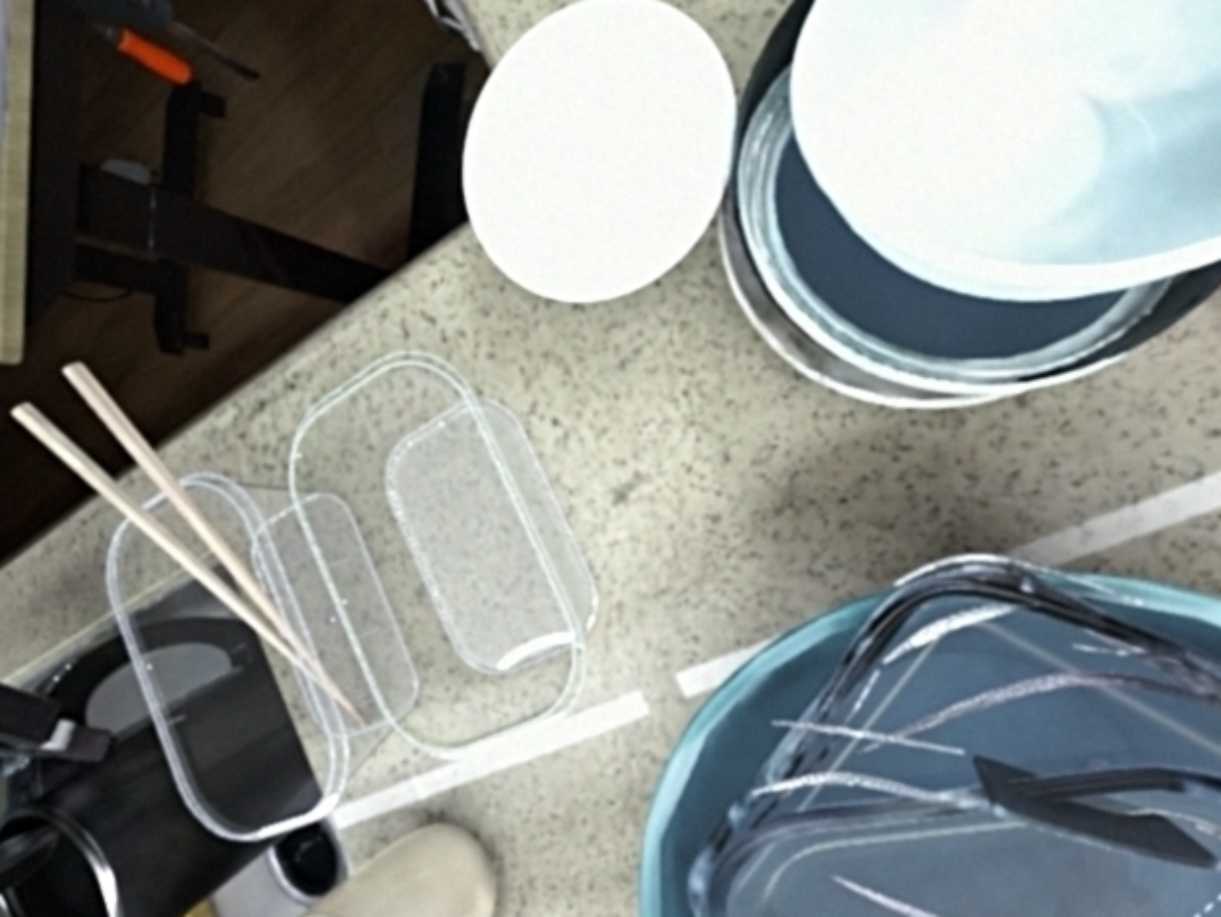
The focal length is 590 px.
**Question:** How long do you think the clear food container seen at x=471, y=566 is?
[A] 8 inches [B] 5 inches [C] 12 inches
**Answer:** A

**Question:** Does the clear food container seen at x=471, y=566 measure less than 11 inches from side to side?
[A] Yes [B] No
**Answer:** A

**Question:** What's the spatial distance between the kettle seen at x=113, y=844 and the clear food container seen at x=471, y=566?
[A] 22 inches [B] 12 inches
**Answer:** B

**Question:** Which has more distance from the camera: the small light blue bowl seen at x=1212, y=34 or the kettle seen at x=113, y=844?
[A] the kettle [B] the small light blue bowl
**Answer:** A

